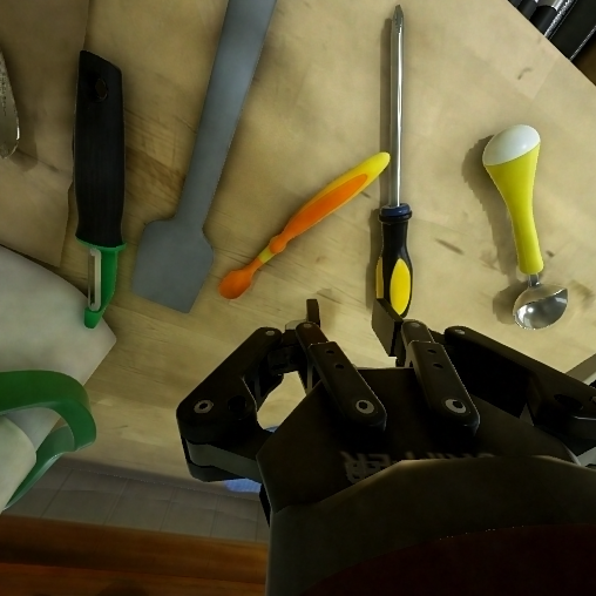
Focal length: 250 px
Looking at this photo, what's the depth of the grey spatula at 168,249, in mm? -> That's 198mm.
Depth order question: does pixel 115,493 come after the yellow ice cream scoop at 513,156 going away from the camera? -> yes
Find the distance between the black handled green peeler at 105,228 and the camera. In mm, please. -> Somewhere near 175mm.
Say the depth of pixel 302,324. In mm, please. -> Approximately 123mm.
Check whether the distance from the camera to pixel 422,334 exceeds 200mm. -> no
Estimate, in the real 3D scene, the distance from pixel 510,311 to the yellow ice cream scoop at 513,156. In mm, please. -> ~159mm
